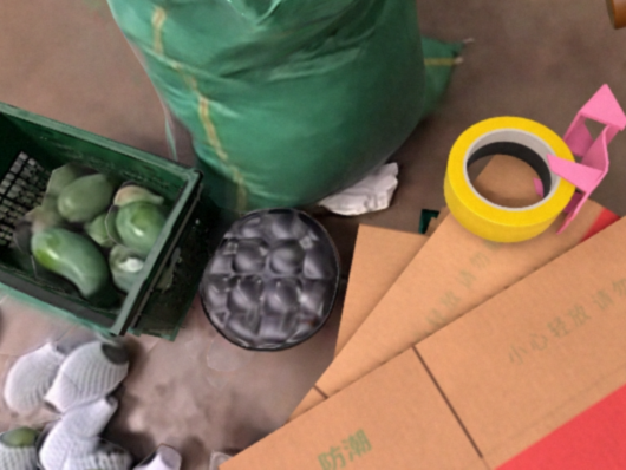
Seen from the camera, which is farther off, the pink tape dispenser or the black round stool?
The black round stool
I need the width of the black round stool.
28.8 cm
